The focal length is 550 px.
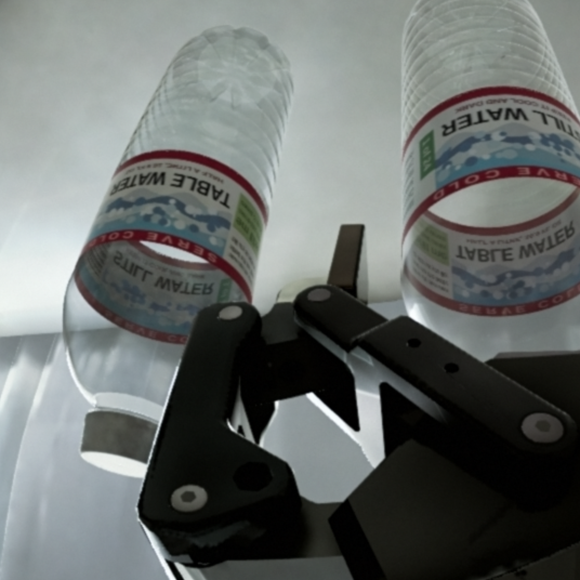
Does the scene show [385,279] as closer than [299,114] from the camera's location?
No

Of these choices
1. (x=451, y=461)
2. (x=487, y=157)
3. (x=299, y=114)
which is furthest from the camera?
(x=299, y=114)

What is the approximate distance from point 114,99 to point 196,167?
142mm

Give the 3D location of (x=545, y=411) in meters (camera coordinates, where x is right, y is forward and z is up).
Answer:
(0.036, 0.070, -0.018)

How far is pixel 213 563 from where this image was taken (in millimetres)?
73

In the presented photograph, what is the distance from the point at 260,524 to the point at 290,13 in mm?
226

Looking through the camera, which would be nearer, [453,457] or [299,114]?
[453,457]

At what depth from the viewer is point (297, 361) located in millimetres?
113

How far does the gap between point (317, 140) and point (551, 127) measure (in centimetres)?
17.4

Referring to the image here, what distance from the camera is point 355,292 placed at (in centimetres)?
12.2

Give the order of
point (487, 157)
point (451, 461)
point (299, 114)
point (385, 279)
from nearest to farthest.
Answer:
point (451, 461) → point (487, 157) → point (299, 114) → point (385, 279)

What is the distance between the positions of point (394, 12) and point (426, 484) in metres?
0.218

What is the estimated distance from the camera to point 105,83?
0.278 metres

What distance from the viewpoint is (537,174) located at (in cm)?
12.2

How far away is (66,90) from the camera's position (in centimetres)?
28.4

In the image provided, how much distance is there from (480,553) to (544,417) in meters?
0.021

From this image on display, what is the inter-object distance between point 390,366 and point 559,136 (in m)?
0.090

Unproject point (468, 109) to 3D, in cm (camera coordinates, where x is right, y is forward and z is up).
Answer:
(4.9, 14.4, 5.1)

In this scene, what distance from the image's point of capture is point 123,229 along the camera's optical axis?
0.164 m

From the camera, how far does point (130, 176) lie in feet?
0.589

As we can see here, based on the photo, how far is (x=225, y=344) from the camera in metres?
0.104

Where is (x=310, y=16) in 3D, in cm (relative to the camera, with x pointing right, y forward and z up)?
(0.6, 23.3, 12.6)

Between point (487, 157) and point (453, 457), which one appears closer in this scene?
point (453, 457)
